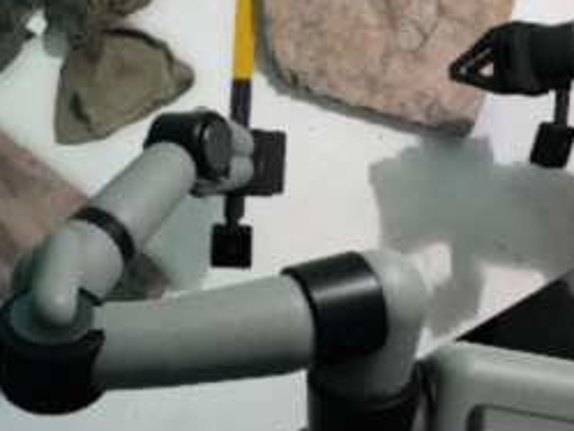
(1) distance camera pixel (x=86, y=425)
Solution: 5.3 feet.
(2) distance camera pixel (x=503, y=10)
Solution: 5.3 feet.
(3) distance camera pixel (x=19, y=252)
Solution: 5.3 feet.
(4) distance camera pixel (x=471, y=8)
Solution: 5.3 feet.
